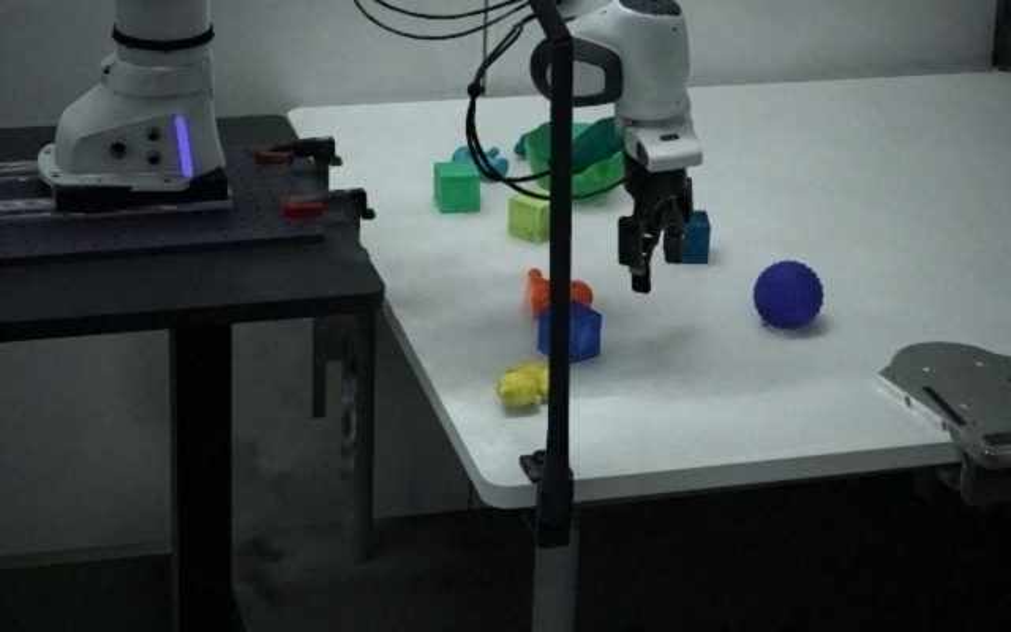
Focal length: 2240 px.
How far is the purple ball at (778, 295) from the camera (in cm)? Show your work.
Real size: about 8.4 cm
Edges: (753, 295), (823, 295)
Size in pixels = 823 - 753 = 70 px
Distance from the camera = focal length * real size / size in pixels = 2240 * 8.4 / 70 = 268.8 cm
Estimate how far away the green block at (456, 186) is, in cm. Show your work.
Real size: about 7.4 cm
Edges: (456, 161), (456, 213)
Size in pixels = 213 - 161 = 52 px
Distance from the camera = focal length * real size / size in pixels = 2240 * 7.4 / 52 = 318.8 cm
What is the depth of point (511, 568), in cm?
364.3
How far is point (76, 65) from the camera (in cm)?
331.0
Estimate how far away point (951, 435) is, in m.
2.501
